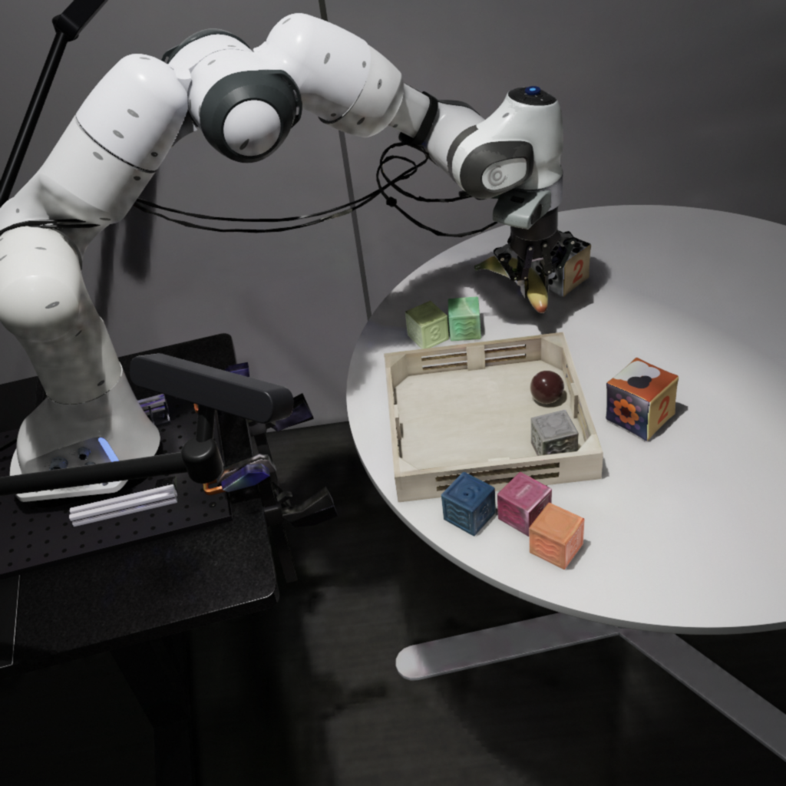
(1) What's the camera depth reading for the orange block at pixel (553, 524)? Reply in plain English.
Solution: Roughly 3.9 feet from the viewpoint.
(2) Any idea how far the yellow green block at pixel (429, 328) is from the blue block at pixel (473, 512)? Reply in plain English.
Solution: It's about 1.4 feet.
